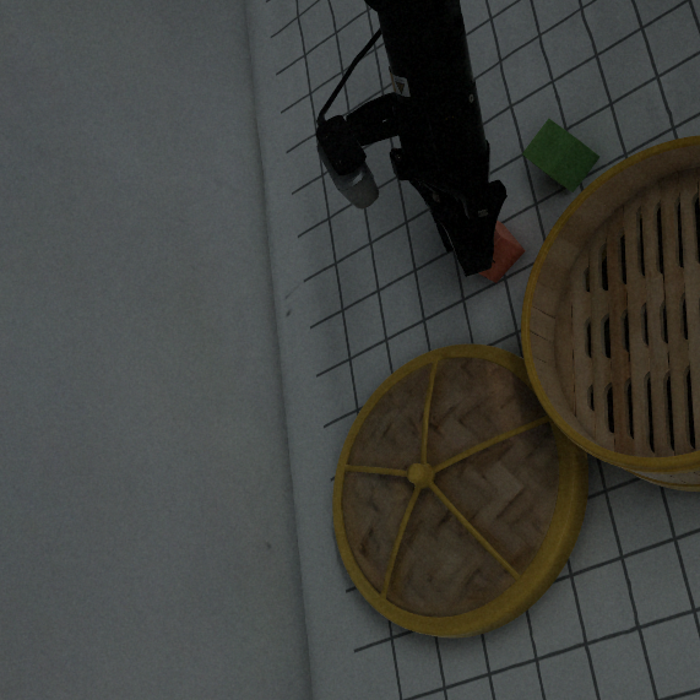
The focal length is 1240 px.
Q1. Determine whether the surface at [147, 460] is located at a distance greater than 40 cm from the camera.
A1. Yes

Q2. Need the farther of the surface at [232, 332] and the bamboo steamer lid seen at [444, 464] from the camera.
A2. The surface at [232, 332]

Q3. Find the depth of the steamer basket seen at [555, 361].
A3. 86.7 cm

